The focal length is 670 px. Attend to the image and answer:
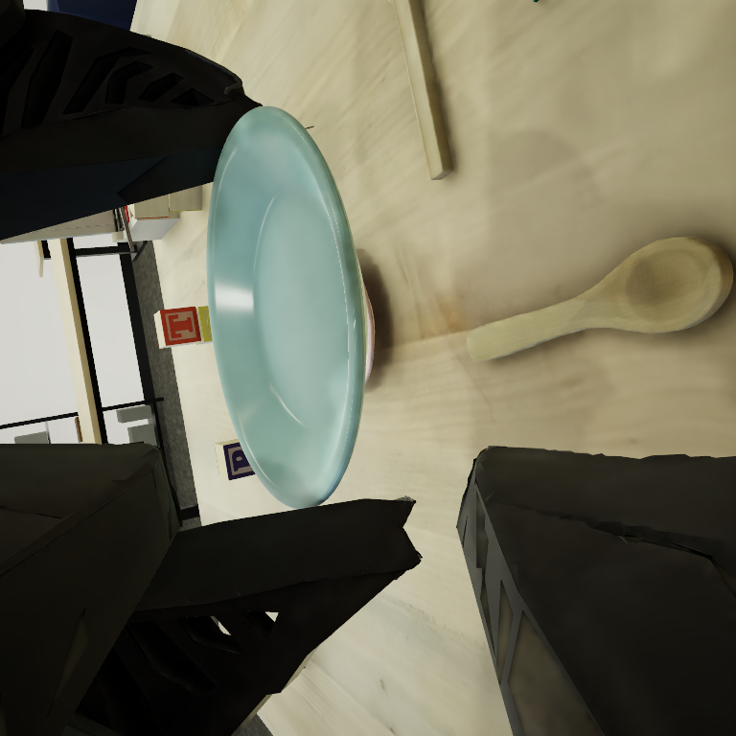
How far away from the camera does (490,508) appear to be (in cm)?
6.3

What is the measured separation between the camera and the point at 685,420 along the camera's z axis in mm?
186

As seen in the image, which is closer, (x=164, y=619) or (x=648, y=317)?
(x=164, y=619)

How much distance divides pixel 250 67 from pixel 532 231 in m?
0.290

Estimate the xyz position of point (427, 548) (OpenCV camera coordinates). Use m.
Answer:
(0.029, 0.088, 0.327)

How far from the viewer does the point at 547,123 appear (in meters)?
0.215

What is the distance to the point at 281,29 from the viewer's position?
38.6 cm

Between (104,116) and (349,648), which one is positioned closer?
(104,116)

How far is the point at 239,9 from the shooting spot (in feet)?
1.445

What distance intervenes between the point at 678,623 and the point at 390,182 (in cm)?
28.7

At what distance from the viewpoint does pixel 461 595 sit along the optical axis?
306mm

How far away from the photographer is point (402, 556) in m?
0.116

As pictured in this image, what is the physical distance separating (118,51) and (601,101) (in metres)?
0.132

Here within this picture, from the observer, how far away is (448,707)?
33.4 cm

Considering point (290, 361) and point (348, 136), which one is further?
point (348, 136)

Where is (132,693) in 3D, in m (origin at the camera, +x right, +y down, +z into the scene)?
(-0.038, 0.053, 0.109)

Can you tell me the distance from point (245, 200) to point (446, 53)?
5.73 inches
